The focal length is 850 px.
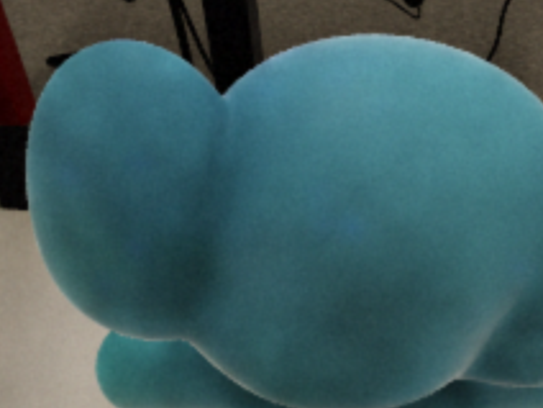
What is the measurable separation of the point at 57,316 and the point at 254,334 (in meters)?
0.194

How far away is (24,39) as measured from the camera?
5.535 ft

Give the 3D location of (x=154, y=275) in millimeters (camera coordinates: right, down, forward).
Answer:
(-12, 7, 90)

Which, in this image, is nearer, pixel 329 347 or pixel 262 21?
pixel 329 347

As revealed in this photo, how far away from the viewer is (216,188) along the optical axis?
8.5 centimetres

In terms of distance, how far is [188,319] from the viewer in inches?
3.68

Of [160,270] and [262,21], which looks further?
[262,21]

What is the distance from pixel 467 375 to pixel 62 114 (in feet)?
0.177

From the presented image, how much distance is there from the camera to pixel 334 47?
0.282ft

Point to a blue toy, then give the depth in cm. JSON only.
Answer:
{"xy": [347, 334], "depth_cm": 8.5}

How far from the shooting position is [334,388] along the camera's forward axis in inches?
3.51

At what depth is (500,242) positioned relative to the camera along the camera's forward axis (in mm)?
82

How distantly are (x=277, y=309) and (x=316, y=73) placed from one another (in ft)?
0.078

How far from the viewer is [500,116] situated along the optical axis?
0.267 ft

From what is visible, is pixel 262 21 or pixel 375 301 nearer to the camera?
pixel 375 301

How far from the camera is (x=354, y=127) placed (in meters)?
0.079

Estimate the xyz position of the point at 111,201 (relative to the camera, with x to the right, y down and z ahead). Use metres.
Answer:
(-0.015, 0.000, 0.086)

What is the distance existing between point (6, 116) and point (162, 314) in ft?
1.117
